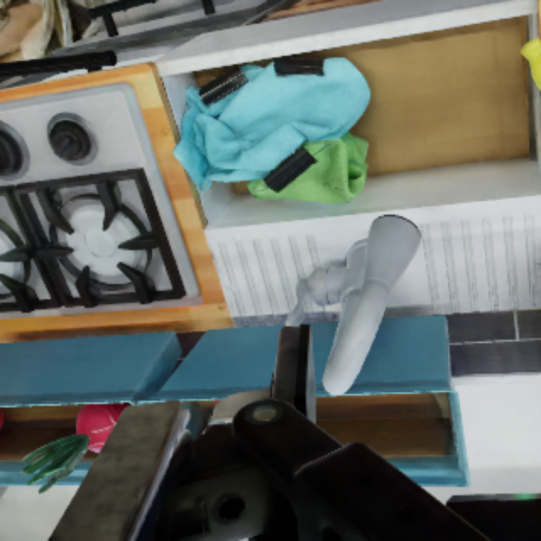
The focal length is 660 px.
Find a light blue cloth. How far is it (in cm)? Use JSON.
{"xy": [235, 137], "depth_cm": 63.8}
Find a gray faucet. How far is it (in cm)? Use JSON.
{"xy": [345, 366], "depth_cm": 42.3}
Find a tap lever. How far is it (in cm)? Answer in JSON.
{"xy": [318, 291], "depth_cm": 58.7}
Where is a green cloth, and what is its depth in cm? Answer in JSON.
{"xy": [310, 171], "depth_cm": 61.5}
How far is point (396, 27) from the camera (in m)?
0.535
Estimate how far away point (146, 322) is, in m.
0.721
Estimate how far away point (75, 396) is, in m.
0.577
